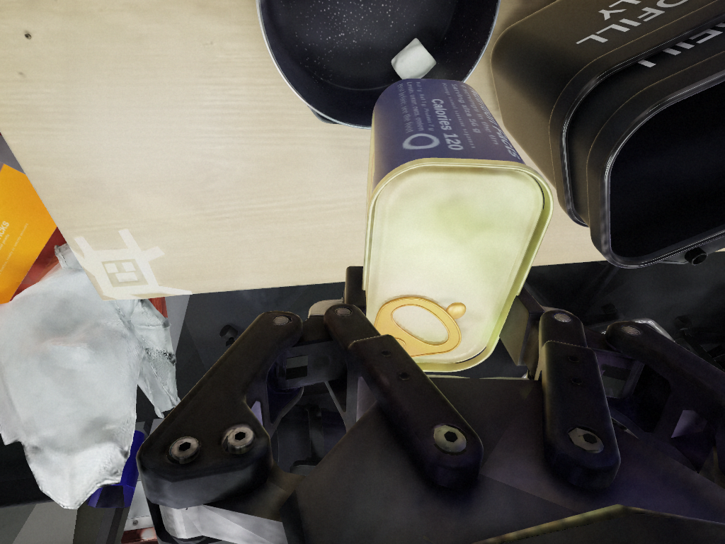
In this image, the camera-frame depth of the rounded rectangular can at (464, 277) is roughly 14cm.
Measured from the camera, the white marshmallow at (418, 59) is 34cm away.
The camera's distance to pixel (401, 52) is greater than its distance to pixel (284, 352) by 23cm.
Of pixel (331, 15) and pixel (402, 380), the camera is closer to pixel (402, 380).
